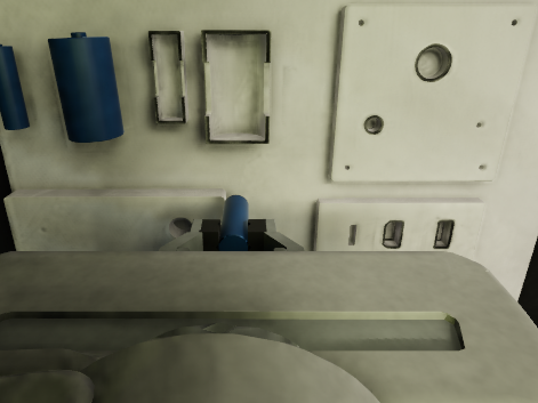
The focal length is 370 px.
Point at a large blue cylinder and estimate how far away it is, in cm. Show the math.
Position in the image: (88, 86)
Opposite edges: (77, 32), (98, 141)
Apparent size = √((98 − 77)² + (141 − 32)²) = 111 px
Actual size ≈ 6.2 cm
Depth = focal length × actual size ÷ apparent size = 370 × 6.2 ÷ 111 = 20.7 cm
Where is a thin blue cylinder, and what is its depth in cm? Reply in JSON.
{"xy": [9, 79], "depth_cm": 22.5}
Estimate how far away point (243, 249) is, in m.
0.19
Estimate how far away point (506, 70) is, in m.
0.23
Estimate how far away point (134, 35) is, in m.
0.23
